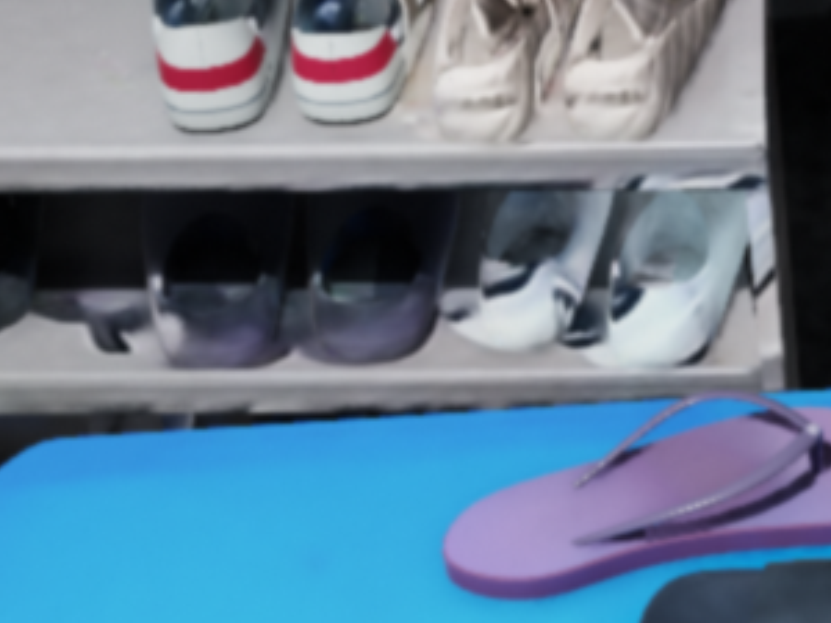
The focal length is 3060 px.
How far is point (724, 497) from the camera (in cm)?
160.0
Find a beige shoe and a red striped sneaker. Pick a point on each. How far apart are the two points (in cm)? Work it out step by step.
Beige shoe: pixel (505, 78), depth ≈ 191.9 cm
Red striped sneaker: pixel (353, 70), depth ≈ 193.7 cm
Offset in the image plane ≈ 9.9 cm
Depth offset = 193.7 - 191.9 = 1.8 cm
Straight-line distance = √(offset in the image plane² + depth offset²) = √(9.9² + 1.8²) = 10.1 cm
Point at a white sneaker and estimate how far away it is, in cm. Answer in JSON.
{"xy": [524, 272], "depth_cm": 207.6}
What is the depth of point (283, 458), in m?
1.70
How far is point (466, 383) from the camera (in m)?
2.07
